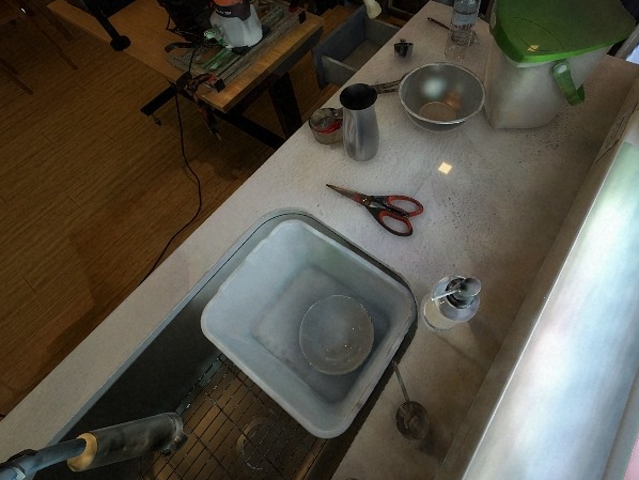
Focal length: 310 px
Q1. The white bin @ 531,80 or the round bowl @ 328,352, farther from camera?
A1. The round bowl

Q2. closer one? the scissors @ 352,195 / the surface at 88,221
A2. The scissors @ 352,195

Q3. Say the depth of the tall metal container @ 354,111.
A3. 22.3 inches

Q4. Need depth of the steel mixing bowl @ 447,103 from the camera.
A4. 28.7 inches

